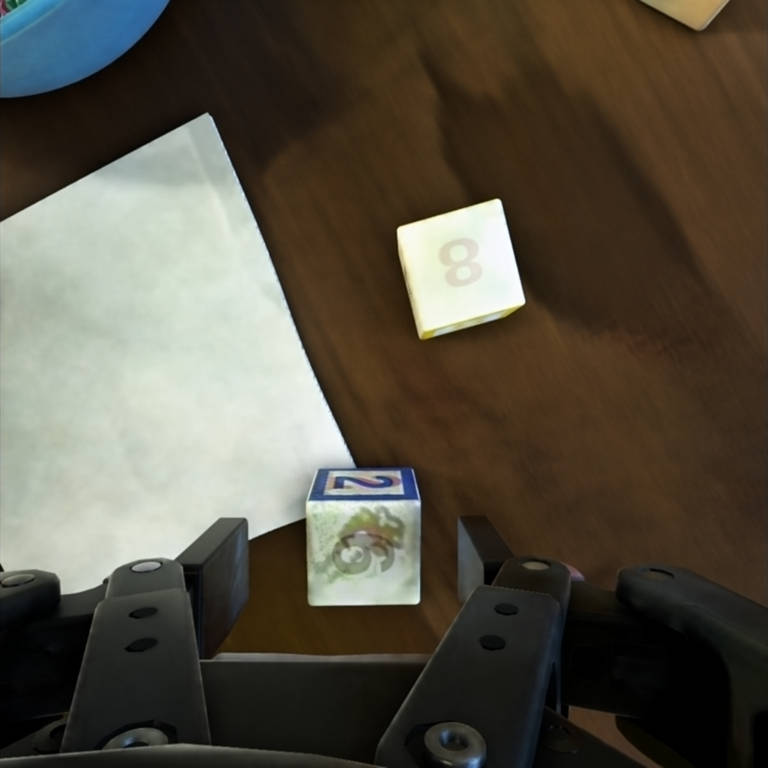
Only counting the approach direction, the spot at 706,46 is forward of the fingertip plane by 3 cm.
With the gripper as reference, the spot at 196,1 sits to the left.
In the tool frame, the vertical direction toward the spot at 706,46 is up.
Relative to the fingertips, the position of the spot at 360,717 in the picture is lower.
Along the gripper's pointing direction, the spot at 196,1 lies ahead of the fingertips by 4 cm.
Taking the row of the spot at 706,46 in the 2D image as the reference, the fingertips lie below it.
